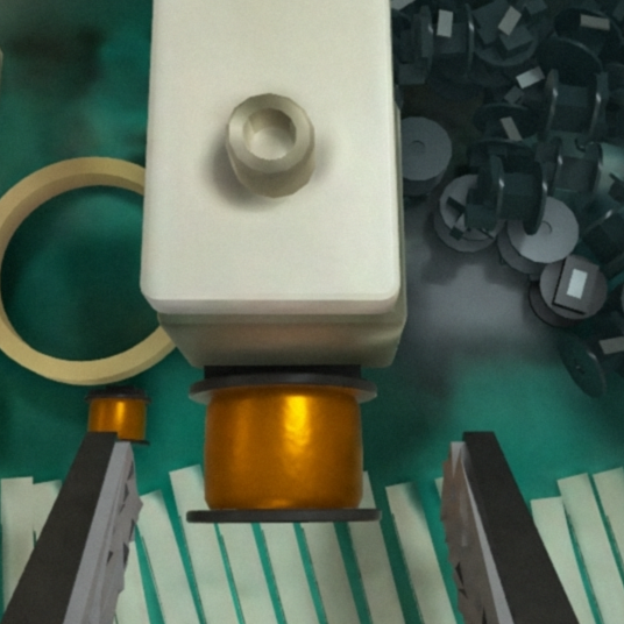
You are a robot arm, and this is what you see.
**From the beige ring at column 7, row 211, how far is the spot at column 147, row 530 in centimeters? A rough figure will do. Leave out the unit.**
15

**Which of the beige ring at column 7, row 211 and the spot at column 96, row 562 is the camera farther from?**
beige ring at column 7, row 211

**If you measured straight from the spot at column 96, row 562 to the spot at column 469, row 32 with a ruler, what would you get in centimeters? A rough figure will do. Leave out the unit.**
30

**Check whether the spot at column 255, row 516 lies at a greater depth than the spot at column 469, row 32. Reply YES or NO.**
NO

